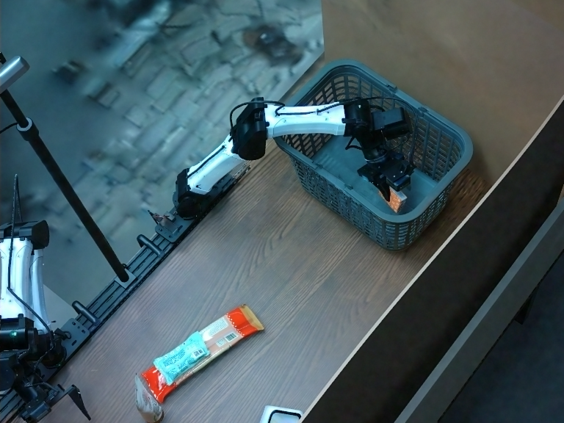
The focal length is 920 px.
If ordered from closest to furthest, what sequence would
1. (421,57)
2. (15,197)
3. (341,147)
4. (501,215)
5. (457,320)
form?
(501,215) → (457,320) → (15,197) → (421,57) → (341,147)

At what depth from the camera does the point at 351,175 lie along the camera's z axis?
2411mm

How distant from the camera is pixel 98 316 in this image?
90.53 inches

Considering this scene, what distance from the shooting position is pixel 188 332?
227.8 centimetres

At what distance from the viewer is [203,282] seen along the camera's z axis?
2.34 metres

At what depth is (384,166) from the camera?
2.15 metres

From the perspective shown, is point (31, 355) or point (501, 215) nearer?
point (501, 215)

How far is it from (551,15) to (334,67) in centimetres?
65.0

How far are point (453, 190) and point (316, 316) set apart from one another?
493 millimetres

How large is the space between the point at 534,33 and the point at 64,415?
137.8 cm

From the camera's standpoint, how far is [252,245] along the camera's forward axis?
2.37 m

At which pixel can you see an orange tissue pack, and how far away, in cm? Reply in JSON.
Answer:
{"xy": [399, 196], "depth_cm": 220.0}

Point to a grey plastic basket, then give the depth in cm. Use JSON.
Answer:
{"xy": [333, 160], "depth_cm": 243.8}

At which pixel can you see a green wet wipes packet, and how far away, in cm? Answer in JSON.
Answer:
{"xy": [187, 360], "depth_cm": 217.8}

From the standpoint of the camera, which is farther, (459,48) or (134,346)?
(134,346)

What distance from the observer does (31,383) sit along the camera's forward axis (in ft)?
6.47

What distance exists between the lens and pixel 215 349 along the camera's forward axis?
7.257 feet

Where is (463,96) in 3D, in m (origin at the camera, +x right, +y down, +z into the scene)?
(0.429, -0.272, 2.178)

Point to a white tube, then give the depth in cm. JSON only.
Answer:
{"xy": [148, 407], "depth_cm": 206.8}

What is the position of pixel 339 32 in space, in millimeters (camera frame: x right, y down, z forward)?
(150, -465, 2397)

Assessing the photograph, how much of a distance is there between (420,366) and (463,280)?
0.768 feet
